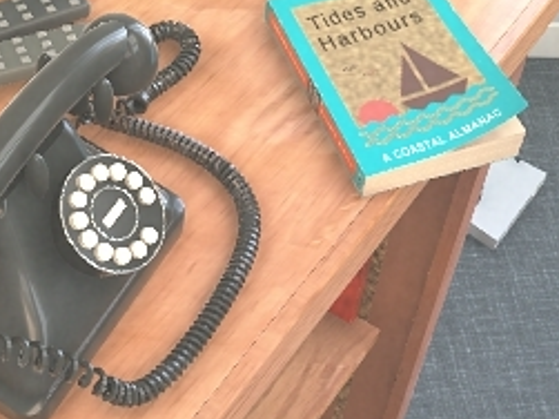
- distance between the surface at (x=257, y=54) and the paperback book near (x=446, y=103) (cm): 16
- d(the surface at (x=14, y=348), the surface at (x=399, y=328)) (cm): 87
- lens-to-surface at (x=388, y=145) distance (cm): 91
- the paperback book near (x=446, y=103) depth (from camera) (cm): 93
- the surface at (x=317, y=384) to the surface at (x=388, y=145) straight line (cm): 68
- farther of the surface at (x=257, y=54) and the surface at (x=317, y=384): surface at (x=317, y=384)
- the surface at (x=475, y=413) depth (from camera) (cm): 203
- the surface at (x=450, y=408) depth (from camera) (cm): 203
